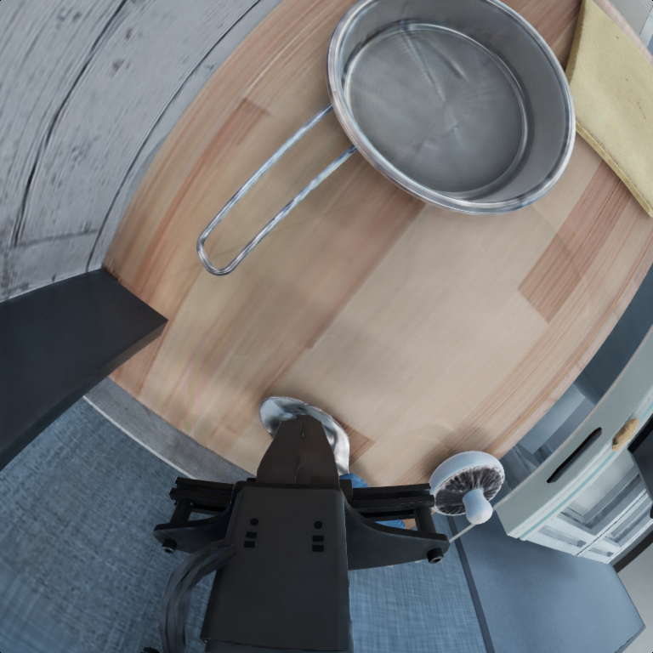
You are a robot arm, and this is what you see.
Depth-wise, which is further back, the silver metal pot @ [440, 80] or the spot at pixel [343, 478]? Answer in JSON.
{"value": "spot at pixel [343, 478]"}
camera to the spot at pixel [478, 616] distance pls
In millimetres, please. Answer in JSON.
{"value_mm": 178}
Tell me how far it is between the silver metal pot @ [440, 80] and the spot at pixel [478, 616]. In millimetres, please. Answer in JSON.
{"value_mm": 384}
Checking: how far is the spot at pixel [541, 138] from my camera right now, in millimetres? Answer in JSON.
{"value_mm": 97}
